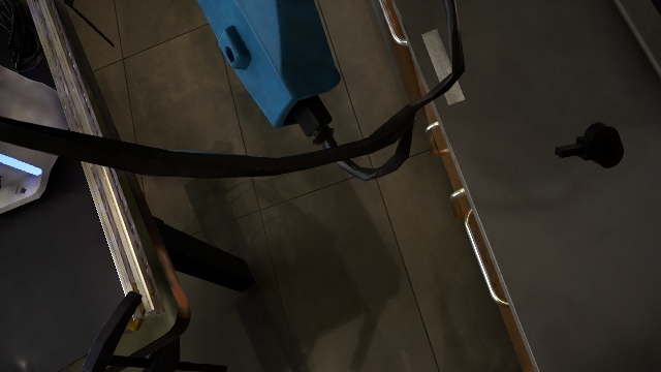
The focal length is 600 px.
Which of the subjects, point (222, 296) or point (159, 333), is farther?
point (222, 296)

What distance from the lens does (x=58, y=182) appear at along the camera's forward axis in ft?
2.31

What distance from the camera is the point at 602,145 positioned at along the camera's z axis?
0.16m

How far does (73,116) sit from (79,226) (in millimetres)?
127

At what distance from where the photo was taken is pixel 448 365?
125.9cm

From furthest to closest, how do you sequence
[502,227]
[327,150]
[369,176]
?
[502,227], [369,176], [327,150]

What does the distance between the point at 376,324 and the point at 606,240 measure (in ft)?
3.02

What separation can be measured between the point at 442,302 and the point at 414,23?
0.87 m

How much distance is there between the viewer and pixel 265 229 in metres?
1.47

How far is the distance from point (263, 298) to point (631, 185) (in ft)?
3.49

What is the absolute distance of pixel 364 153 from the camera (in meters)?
0.19

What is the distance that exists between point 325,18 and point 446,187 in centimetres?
58.7

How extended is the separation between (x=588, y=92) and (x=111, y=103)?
1495 millimetres

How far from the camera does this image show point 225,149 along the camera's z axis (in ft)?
5.15

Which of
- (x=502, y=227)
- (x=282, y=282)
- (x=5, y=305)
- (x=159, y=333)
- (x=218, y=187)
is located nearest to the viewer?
(x=502, y=227)

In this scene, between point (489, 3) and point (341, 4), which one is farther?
point (341, 4)

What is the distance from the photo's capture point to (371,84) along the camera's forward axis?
152.0cm

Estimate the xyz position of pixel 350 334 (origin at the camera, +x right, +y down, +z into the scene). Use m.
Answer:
(0.045, 0.329, 1.332)

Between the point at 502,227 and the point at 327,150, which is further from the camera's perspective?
the point at 502,227

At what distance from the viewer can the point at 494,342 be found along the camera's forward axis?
1.25 meters

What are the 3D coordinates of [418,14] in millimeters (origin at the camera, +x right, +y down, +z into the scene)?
(82, -158, 554)

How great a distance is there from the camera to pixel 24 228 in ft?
2.28

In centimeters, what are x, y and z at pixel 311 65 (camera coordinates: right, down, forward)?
(-0.7, -4.3, 21.5)
